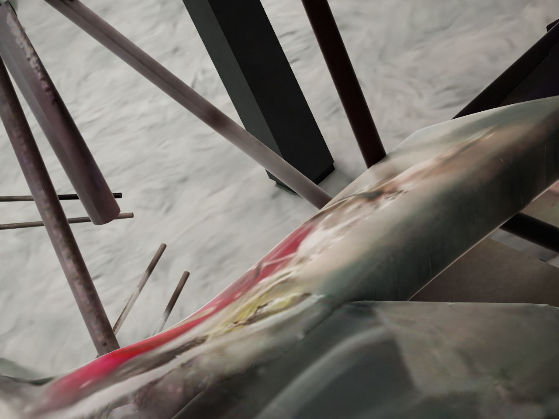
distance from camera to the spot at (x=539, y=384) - 1032 millimeters
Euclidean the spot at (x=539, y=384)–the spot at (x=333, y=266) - 196 millimeters
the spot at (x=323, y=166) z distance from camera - 1723 millimeters
